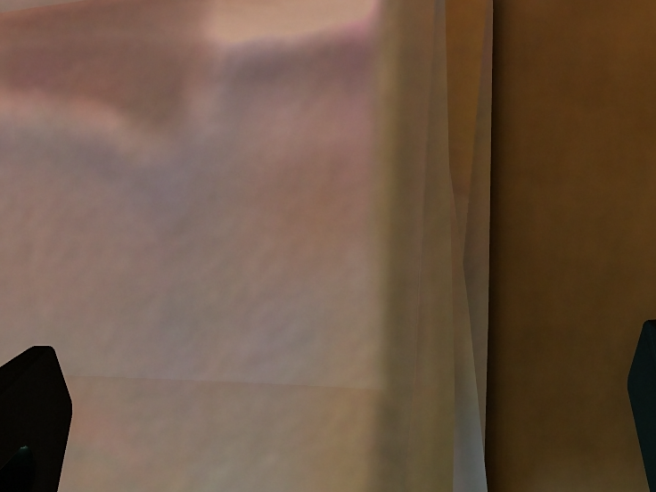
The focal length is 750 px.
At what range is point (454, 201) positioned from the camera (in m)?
0.166

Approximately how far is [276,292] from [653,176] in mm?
83

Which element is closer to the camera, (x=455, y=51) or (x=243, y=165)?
(x=243, y=165)

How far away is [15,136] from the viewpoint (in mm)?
158

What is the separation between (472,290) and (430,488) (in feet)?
0.176

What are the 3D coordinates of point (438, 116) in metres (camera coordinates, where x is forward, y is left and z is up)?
(0.136, -0.020, 0.023)

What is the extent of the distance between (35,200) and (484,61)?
101 millimetres

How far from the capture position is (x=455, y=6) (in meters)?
0.165

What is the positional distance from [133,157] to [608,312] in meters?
0.105

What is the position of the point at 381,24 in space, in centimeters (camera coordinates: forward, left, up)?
(13.2, -0.9, 3.9)

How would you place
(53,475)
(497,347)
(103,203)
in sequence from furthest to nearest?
(497,347)
(103,203)
(53,475)

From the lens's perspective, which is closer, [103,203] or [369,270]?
[369,270]

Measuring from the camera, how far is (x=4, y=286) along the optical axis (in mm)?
163

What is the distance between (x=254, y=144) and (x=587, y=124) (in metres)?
0.074

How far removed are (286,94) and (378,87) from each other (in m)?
0.018

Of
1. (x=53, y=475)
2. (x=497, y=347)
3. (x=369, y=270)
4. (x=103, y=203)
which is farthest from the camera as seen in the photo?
(x=497, y=347)

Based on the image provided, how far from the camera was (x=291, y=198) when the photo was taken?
0.140 m

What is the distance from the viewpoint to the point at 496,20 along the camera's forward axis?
172 millimetres

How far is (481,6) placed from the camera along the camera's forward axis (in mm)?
165

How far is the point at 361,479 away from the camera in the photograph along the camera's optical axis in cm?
13.3

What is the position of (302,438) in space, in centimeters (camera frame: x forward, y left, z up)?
(13.9, 0.5, -3.6)

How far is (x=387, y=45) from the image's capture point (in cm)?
13.2

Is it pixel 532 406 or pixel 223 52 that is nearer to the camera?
pixel 223 52
